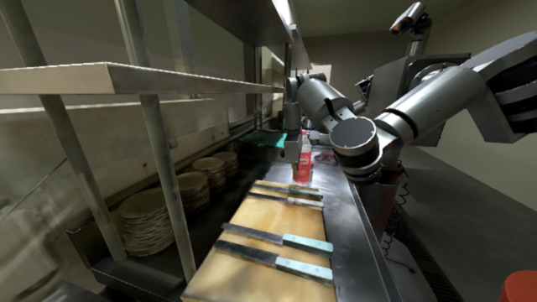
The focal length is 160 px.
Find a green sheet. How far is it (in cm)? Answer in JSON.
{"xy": [258, 137], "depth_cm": 116.9}
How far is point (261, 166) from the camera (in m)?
1.008
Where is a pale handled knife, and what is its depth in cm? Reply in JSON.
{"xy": [303, 194], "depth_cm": 62.7}
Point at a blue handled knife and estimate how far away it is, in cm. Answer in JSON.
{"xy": [293, 268], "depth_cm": 35.3}
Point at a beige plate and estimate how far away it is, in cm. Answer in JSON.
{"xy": [156, 196], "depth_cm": 49.9}
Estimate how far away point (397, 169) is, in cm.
72.9
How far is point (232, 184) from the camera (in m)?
0.814
